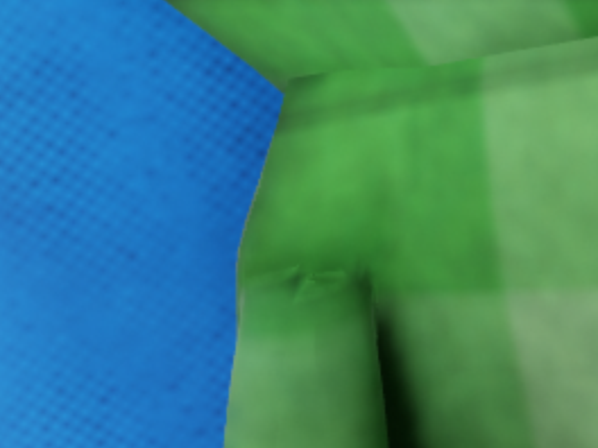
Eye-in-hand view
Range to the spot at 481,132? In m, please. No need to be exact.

approx. 0.12 meters

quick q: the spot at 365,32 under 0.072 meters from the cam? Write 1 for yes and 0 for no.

0

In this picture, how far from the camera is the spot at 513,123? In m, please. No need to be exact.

approx. 0.12 meters

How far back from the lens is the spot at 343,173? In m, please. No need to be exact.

approx. 0.13 meters

